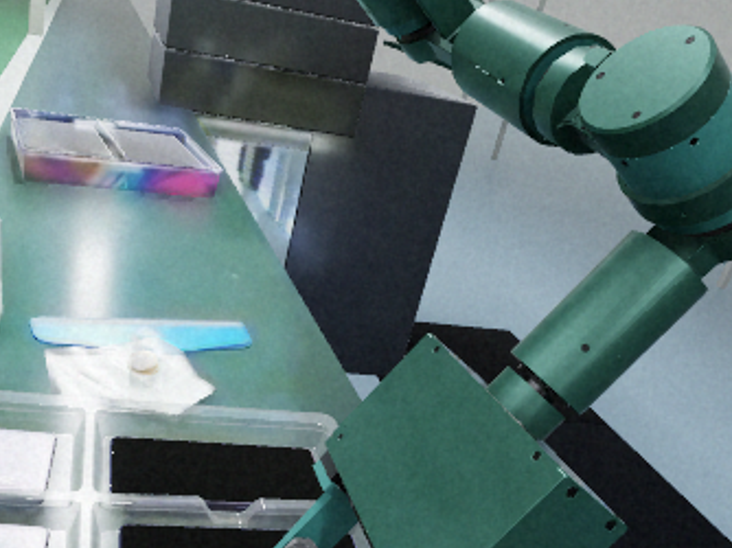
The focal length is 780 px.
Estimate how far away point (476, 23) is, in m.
0.46
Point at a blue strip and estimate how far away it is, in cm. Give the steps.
Position in the image: (235, 336)
Endpoints: (31, 331), (249, 335)
Size in the image = sqrt((249 - 31)^2 + (335 - 331)^2) = 218 px
True size: about 22.7 cm
Depth = focal length * true size / size in the image = 780 * 22.7 / 218 = 81.2 cm
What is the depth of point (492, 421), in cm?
35.1
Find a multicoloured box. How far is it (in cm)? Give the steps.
Position in the image: (145, 176)
Endpoints: (13, 143), (221, 169)
Size in the image = sqrt((221 - 13)^2 + (169 - 143)^2) = 210 px
True size: about 33.7 cm
Depth = focal length * true size / size in the image = 780 * 33.7 / 210 = 125.2 cm
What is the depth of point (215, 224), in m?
1.20
